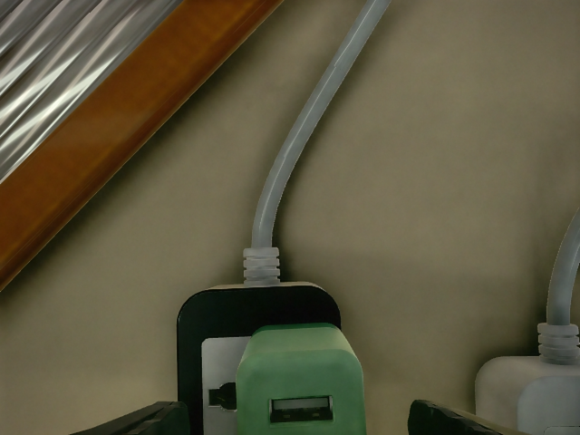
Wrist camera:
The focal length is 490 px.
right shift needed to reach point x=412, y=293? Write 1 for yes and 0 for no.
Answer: 1
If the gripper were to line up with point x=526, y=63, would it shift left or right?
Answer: Right.
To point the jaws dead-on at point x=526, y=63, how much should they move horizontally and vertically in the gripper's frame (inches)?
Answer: Right by 3.5 inches, up by 2.3 inches.
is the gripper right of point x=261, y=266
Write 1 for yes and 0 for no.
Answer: 1
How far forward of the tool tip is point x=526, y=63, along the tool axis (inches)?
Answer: Approximately 4.1 inches.
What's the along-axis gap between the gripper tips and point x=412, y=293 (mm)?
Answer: Approximately 54 millimeters.
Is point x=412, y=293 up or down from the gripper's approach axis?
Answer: Down.
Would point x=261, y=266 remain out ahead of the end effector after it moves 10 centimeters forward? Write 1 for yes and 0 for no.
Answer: 0
